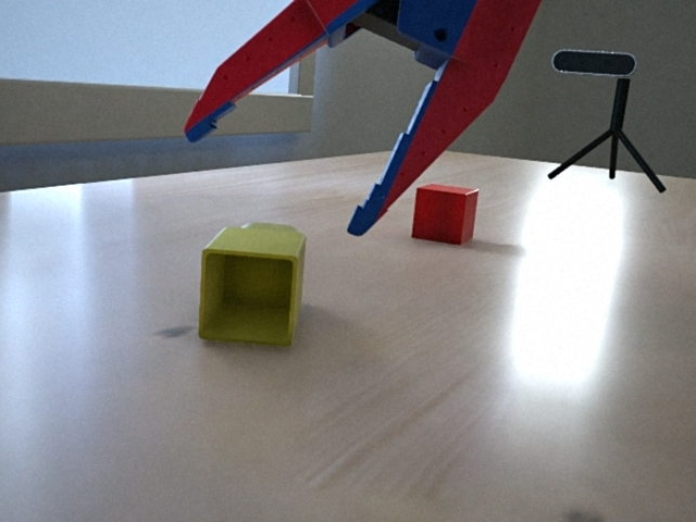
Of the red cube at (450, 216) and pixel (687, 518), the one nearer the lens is pixel (687, 518).
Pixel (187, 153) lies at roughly 954 mm from the camera.
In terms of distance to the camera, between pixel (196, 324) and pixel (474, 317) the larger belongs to pixel (474, 317).
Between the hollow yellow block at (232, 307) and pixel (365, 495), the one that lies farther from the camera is the hollow yellow block at (232, 307).
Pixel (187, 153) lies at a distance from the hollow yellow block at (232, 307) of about 705 mm.
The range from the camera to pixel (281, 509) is 156 mm.
